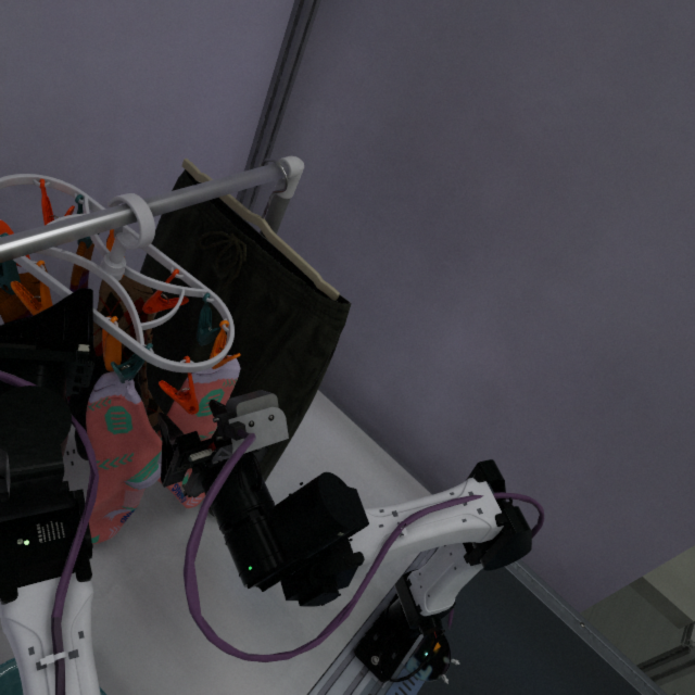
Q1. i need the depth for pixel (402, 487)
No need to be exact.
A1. 125 cm.

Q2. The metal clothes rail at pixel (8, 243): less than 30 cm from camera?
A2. Nope.

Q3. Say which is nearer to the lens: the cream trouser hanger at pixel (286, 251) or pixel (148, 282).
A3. Pixel (148, 282).

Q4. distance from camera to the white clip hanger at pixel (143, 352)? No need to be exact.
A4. 62 cm.

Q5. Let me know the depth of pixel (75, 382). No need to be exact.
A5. 59 cm.

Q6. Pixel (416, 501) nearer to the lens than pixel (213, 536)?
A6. Yep.

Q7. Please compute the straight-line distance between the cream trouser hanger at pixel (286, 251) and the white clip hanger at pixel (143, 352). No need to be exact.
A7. 26 cm.

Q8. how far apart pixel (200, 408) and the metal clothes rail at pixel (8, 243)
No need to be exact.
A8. 33 cm.

